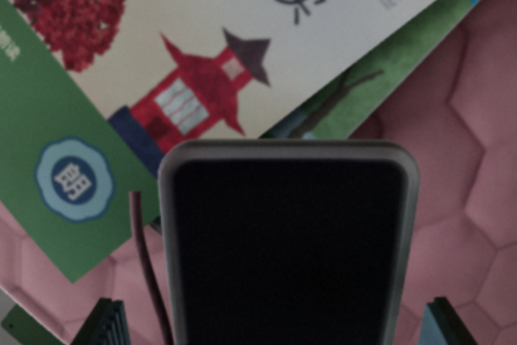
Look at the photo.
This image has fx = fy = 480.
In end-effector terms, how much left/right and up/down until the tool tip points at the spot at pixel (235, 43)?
Left by 1.5 centimetres; up by 7.7 centimetres
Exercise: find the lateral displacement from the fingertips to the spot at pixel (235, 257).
Left by 1.2 centimetres
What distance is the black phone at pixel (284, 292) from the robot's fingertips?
Approx. 3.0 centimetres
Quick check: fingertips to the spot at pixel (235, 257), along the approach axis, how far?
Approx. 2.8 centimetres
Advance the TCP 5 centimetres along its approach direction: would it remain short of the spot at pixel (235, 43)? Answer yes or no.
Yes
